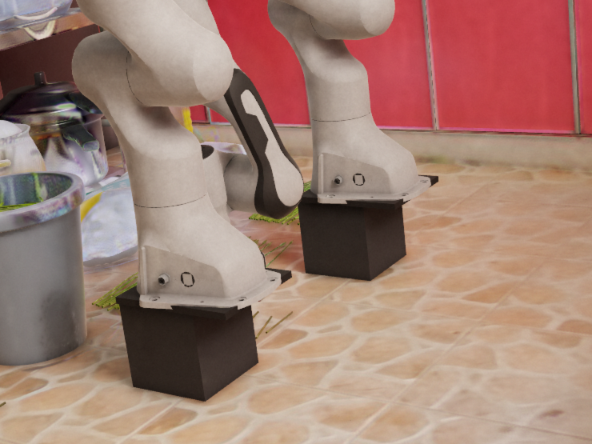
| the spot at [195, 269] depth value | 1.66 metres |
| distance camera to the spot at [19, 222] | 1.81 metres |
| more distant of the spot at [84, 234] / the spot at [213, 40] | The spot at [84, 234] |
| the spot at [266, 246] ↔ the spot at [19, 222] distance | 0.66 metres |
| the spot at [128, 253] z-depth | 2.36 metres |
| straight-line distance the spot at [195, 269] to the spot at [128, 253] | 0.73 metres |
| the spot at [213, 40] to the spot at [175, 384] dist | 0.52 metres |
